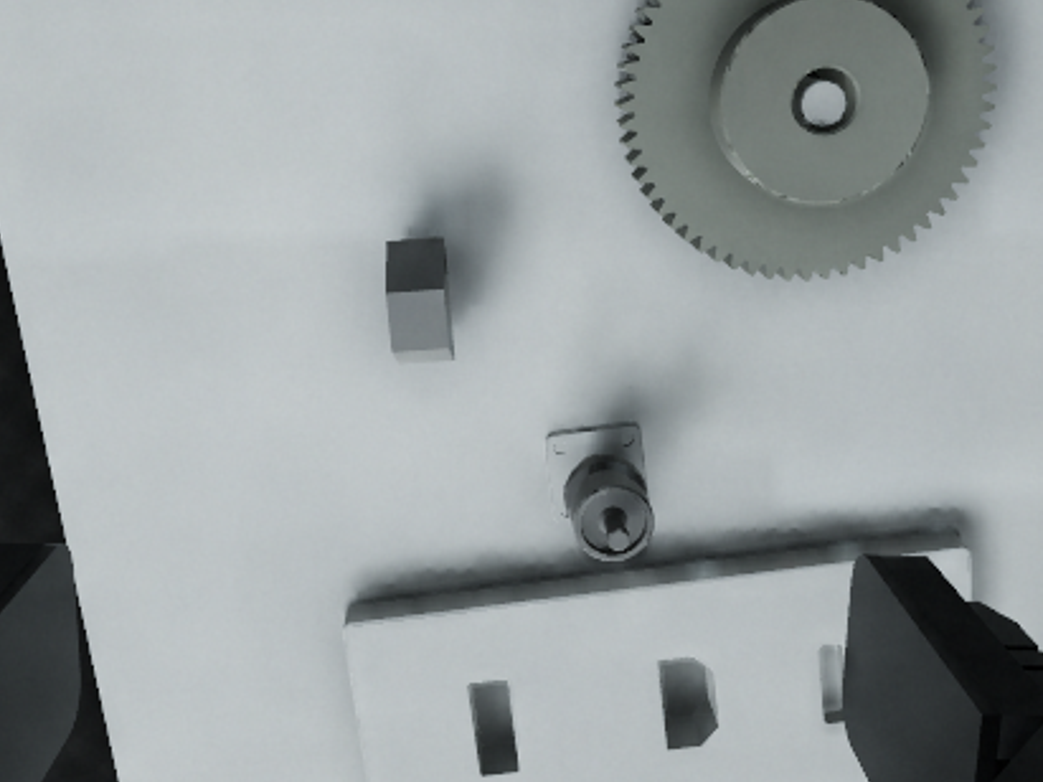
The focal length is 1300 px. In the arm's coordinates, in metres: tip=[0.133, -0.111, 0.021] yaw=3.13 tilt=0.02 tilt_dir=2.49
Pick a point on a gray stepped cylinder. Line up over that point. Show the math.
Gray stepped cylinder: pixel (590, 488)
Spot straight below the gripper: (464, 390)
Error right in the picture ~ 0.021 m
Error up in the picture ~ -0.010 m
Picture right, in the arm's axes = (cos(yaw), sin(yaw)) = (cos(3.13), sin(3.13)) = (-1.000, 0.012)
Picture up, in the arm's axes = (-sin(yaw), cos(yaw)) = (-0.012, -1.000)
Move = error right * picture right + error up * picture up = 0.021 * (-1.000, 0.012) + (-0.010) * (-0.012, -1.000) = (-0.021, 0.010) m
Goal = tip + move = (0.133, -0.111) + (-0.021, 0.010) = (0.112, -0.101) m
Distance to move = sqrt((-0.021)**2 + 0.010**2) = 0.023 m
Lined up to begin with (within 0.02 m)? 0.023 >= 0.02, so no
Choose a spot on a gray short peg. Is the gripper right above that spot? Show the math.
Gray short peg: pixel (417, 318)
Spot straight below the gripper: (464, 390)
Error right in the picture ~ -0.007 m
Error up in the picture ~ 0.019 m
Picture right, in the arm's axes = (cos(yaw), sin(yaw)) = (cos(3.13), sin(3.13)) = (-1.000, 0.012)
Picture up, in the arm's axes = (-sin(yaw), cos(yaw)) = (-0.012, -1.000)
Move = error right * picture right + error up * picture up = -0.007 * (-1.000, 0.012) + 0.019 * (-0.012, -1.000) = (0.007, -0.019) m
Goal = tip + move = (0.133, -0.111) + (0.007, -0.019) = (0.140, -0.130) m
Distance to move = sqrt(0.007**2 + (-0.019)**2) = 0.02025 m
Lined up (within 0.02 m)? 0.02025 >= 0.02, so no
